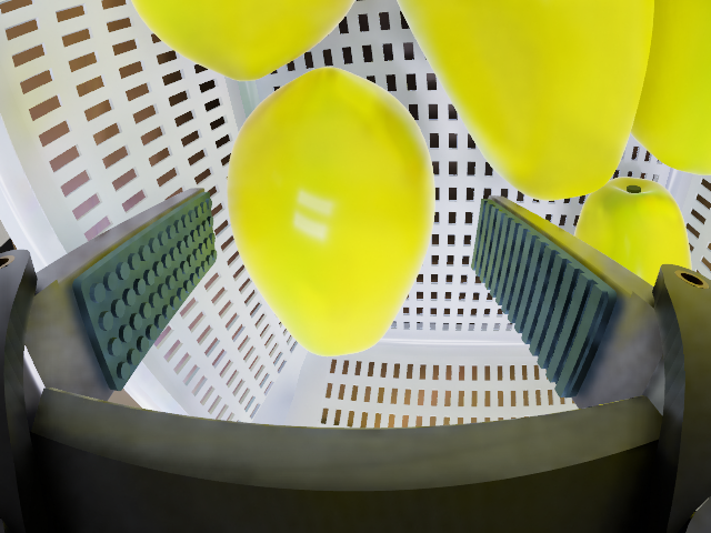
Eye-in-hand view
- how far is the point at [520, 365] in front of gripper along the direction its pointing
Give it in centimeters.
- about 3.9 cm
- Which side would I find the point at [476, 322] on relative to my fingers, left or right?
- right
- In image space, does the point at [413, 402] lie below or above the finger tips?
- below
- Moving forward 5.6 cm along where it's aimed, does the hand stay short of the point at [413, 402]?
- nope
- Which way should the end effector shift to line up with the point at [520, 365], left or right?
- right
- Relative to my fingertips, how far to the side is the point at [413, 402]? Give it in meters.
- right by 0.036 m
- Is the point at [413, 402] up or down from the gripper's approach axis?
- down
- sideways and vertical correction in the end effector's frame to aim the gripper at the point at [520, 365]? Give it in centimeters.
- right by 9.9 cm, down by 9.7 cm
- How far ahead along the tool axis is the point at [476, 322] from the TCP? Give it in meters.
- about 0.050 m
